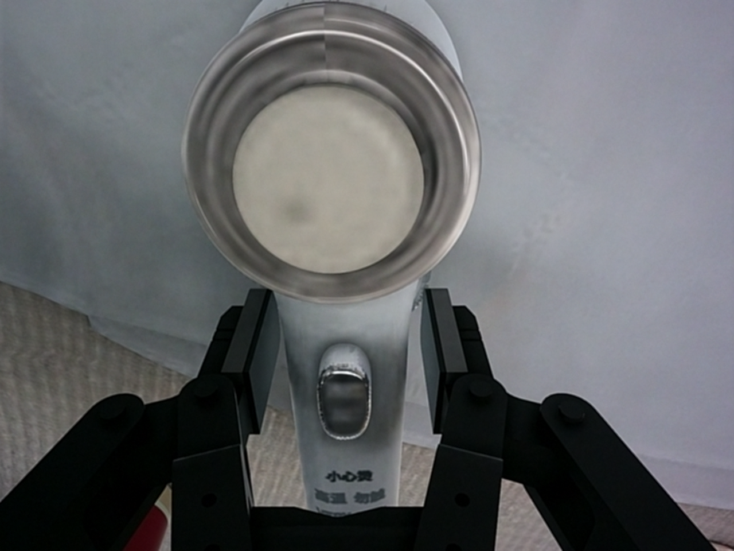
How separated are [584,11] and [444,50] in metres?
0.10

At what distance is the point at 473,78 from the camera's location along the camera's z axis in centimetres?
18.0

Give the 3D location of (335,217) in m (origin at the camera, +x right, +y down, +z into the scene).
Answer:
(-0.005, -0.009, 0.083)

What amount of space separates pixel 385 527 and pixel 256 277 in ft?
0.16

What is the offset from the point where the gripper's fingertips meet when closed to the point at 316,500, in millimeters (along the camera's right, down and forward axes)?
(-9, 50, -7)

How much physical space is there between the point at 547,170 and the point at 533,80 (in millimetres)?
36

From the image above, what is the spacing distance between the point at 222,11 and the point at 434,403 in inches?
5.65

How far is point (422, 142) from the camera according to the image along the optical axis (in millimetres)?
84

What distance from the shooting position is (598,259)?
0.722 ft

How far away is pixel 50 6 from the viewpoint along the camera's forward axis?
170mm

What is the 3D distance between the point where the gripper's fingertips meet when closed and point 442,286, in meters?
0.09

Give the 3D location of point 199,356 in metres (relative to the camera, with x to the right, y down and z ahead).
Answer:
(-0.084, 0.041, 0.255)

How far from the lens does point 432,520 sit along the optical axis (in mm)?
82

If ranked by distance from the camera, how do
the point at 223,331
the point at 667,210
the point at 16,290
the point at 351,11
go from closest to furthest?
the point at 351,11 < the point at 223,331 < the point at 667,210 < the point at 16,290

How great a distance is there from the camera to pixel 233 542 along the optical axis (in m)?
0.08

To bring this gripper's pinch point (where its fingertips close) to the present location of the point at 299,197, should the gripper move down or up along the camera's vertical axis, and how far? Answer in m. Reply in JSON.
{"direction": "up", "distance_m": 0.026}

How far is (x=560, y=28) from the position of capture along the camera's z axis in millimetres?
170

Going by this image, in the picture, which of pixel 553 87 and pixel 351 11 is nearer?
pixel 351 11

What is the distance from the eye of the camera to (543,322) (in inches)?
9.43

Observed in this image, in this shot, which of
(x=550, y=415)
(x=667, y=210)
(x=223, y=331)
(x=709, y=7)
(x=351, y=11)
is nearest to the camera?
(x=351, y=11)

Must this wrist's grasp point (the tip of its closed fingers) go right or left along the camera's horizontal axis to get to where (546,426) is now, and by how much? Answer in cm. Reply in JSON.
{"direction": "right", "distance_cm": 4.2}

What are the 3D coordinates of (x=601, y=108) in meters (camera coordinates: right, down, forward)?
(0.086, -0.061, 0.185)

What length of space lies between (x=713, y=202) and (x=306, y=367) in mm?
182

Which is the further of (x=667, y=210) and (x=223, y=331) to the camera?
(x=667, y=210)

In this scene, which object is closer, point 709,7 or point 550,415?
point 550,415

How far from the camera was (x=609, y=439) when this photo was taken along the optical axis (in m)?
0.10
